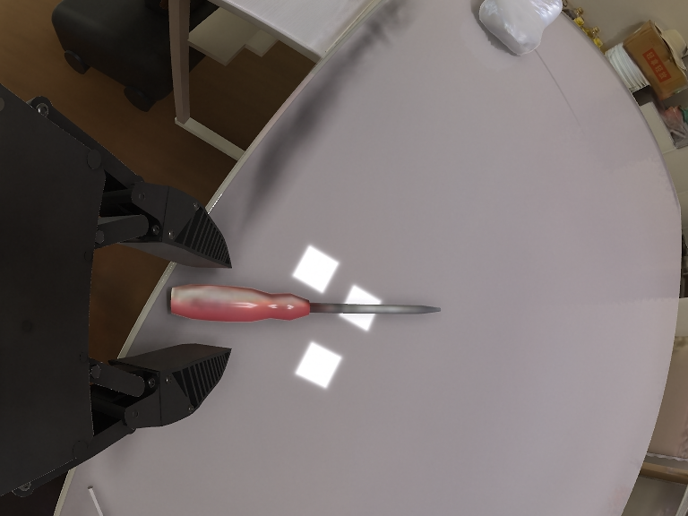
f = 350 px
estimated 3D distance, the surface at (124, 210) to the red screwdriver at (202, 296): 3.1 in
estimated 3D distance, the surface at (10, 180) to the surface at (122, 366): 3.4 in
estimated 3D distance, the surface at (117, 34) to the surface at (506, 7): 32.9 in
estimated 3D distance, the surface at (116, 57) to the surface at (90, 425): 36.2 in
